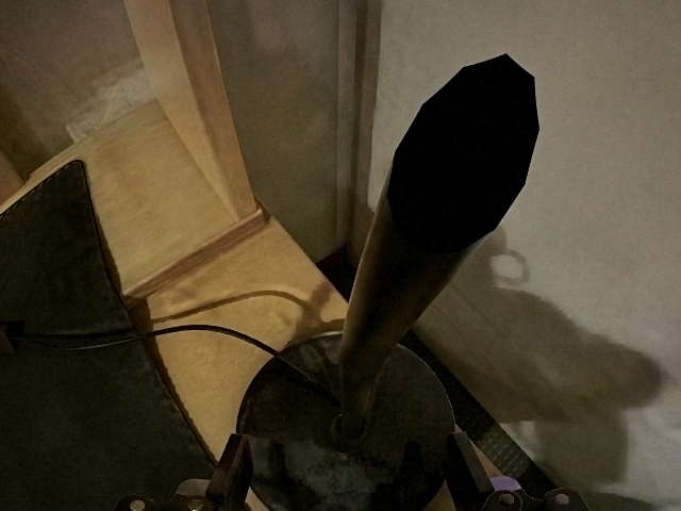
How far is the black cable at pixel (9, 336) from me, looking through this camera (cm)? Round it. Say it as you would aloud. Sixteen centimetres.
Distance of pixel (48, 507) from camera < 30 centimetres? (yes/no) Yes.
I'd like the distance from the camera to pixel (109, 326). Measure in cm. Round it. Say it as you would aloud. Nineteen centimetres.
